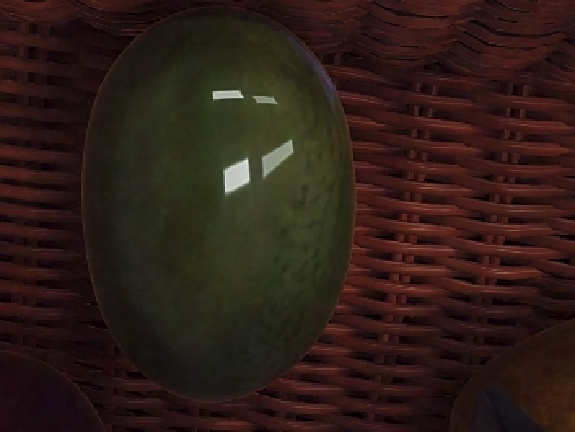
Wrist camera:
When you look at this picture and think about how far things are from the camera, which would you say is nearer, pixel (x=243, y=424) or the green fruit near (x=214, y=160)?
The green fruit near (x=214, y=160).
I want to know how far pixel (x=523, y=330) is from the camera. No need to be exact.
~0.25 metres.
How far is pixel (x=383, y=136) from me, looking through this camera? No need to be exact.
~0.23 metres.
